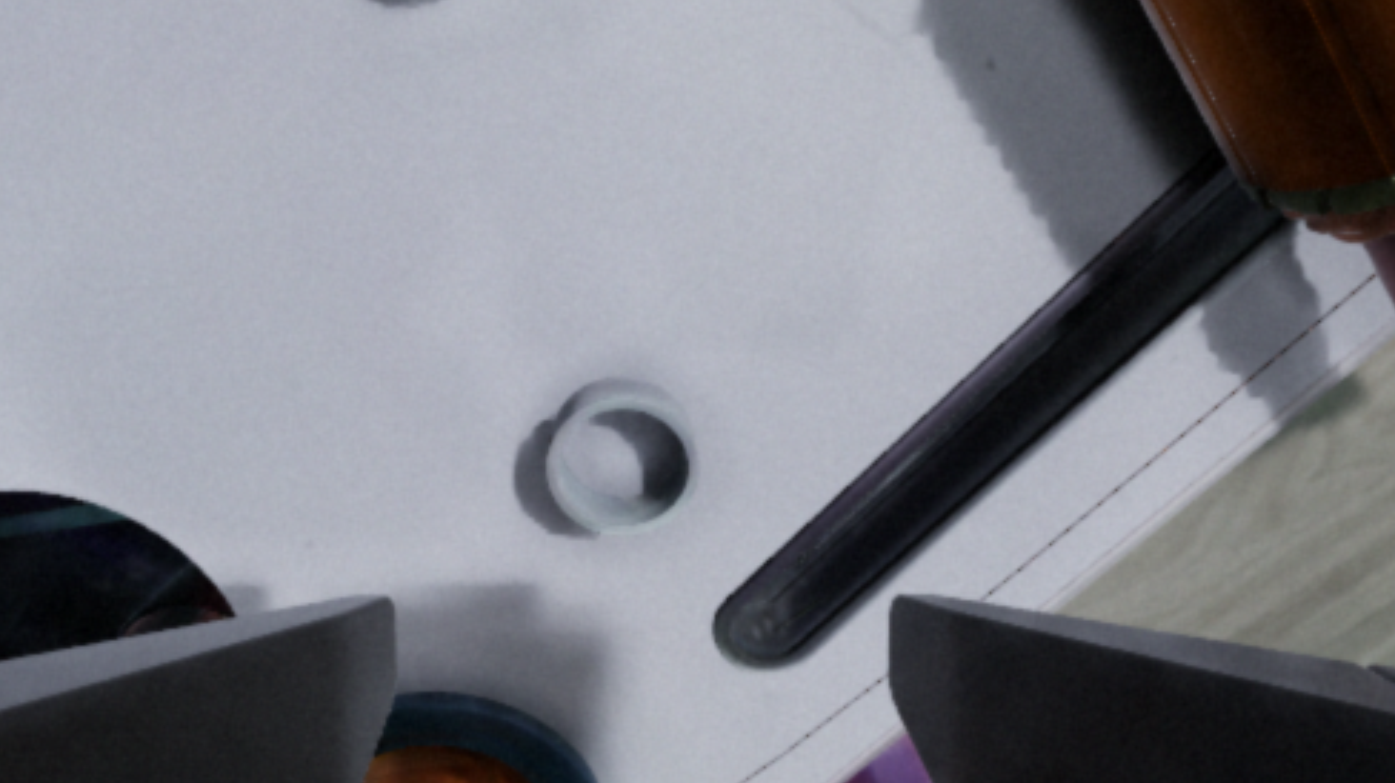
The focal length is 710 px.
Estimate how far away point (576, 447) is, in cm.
13.6
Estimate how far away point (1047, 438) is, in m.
0.133
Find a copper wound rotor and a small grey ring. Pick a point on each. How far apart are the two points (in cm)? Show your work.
Copper wound rotor: pixel (1387, 78), depth ≈ 8.7 cm
Small grey ring: pixel (621, 512), depth ≈ 13.2 cm
Difference across the image ≈ 11.5 cm
Depth difference = 13.2 - 8.7 = 4.5 cm
Distance = √(difference across the image² + depth difference²) = √(11.5² + 4.5²) = 12.3 cm
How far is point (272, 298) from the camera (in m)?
0.128
